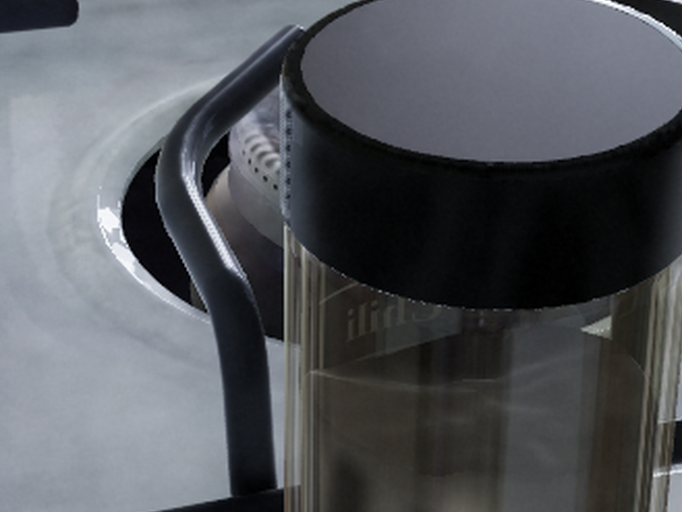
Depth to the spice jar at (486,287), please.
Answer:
Approx. 26.4 centimetres.
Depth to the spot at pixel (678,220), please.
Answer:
Approx. 27.2 centimetres.
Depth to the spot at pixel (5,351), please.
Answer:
Approx. 44.3 centimetres.
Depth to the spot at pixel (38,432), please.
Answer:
Approx. 42.2 centimetres.
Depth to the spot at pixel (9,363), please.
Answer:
Approx. 43.9 centimetres.
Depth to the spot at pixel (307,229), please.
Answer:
Approx. 27.3 centimetres.
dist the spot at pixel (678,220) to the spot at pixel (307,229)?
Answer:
Approx. 3.8 centimetres.
